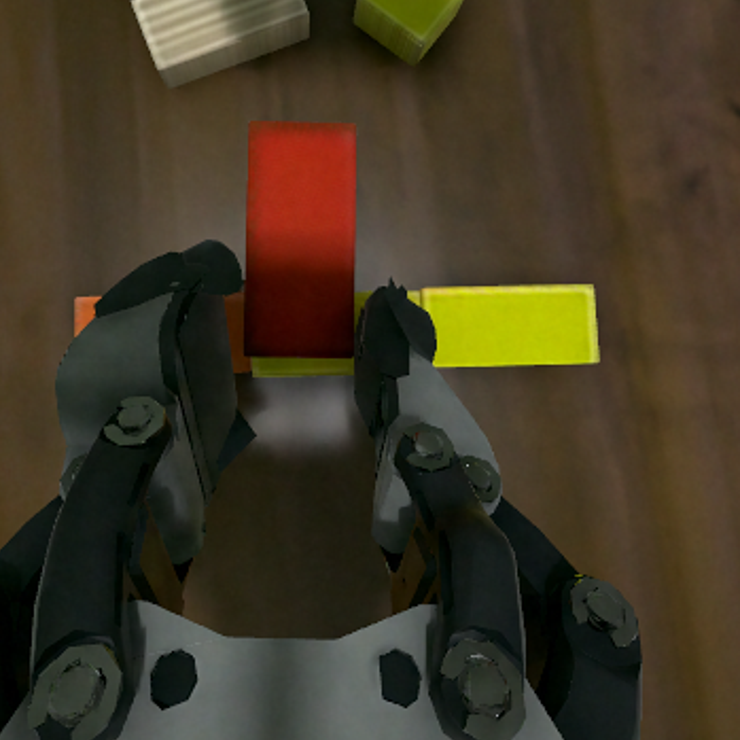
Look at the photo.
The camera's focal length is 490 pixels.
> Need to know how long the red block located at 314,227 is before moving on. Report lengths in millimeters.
About 62 mm, I think.
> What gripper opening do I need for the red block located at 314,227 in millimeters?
Just about 28 mm.
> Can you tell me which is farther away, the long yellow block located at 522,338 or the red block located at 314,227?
The long yellow block.
